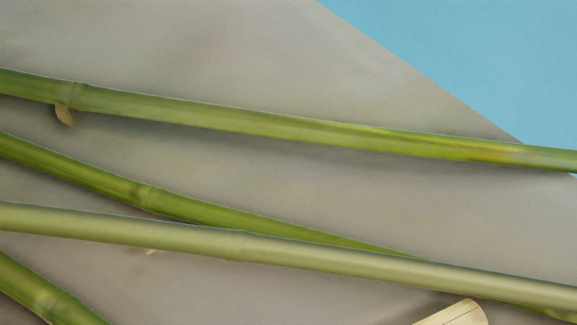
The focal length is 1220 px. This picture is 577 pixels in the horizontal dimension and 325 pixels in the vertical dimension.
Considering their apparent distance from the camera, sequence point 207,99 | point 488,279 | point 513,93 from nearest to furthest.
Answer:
1. point 488,279
2. point 207,99
3. point 513,93

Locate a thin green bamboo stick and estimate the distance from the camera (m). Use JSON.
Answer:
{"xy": [539, 291], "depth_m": 0.562}

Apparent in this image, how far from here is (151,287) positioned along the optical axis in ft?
1.90

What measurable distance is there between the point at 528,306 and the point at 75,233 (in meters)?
0.22

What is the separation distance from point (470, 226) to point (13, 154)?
0.23 metres

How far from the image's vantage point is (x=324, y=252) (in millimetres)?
562

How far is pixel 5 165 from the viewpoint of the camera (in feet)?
2.03

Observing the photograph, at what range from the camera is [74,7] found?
2.306 ft

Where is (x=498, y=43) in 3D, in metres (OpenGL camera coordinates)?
(0.229, 0.129, -1.329)

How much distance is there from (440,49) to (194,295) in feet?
2.85

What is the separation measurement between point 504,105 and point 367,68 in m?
0.72

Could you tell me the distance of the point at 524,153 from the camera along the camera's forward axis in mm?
627

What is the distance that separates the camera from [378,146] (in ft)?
2.06

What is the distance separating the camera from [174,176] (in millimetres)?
627

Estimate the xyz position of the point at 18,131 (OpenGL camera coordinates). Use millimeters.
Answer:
(-140, 16, -636)

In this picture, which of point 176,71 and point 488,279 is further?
point 176,71

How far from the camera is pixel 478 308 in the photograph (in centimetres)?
56.3

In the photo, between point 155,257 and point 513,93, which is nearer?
point 155,257
